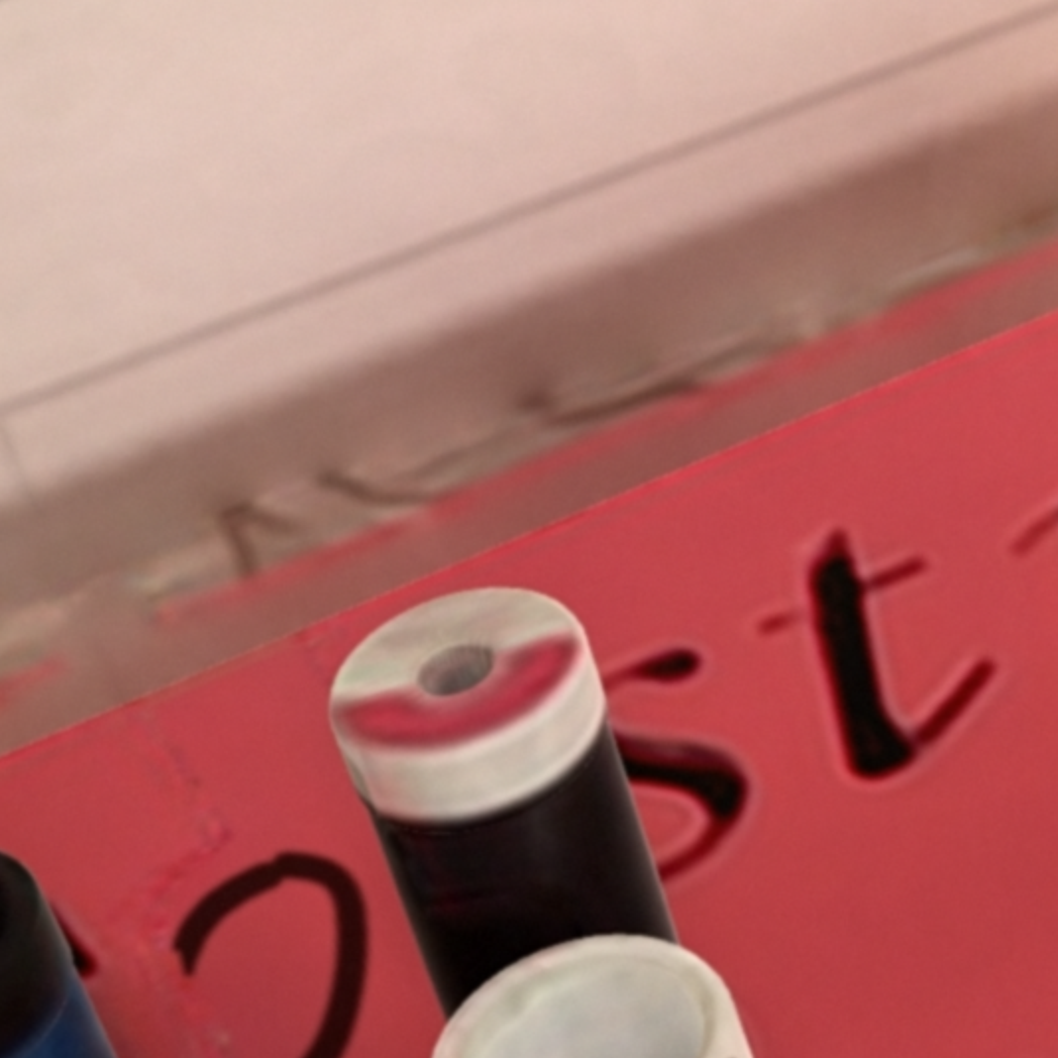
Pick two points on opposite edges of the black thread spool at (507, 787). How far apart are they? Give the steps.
Physical size ≈ 1.7 cm
Opposite edges: (376, 832), (617, 751)
Size in pixels = sqrt((617 - 376)^2 + (832 - 751)^2) = 254 px
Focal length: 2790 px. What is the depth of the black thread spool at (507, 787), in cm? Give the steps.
Depth = focal length * physical size / size in pixels = 2790 * 1.7 / 254 = 18.7 cm
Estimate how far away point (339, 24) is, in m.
0.37
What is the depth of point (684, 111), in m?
0.39
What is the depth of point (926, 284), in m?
0.41
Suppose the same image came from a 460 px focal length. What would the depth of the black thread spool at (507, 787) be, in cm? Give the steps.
Depth = focal length * physical size / size in pixels = 460 * 1.7 / 254 = 3.1 cm
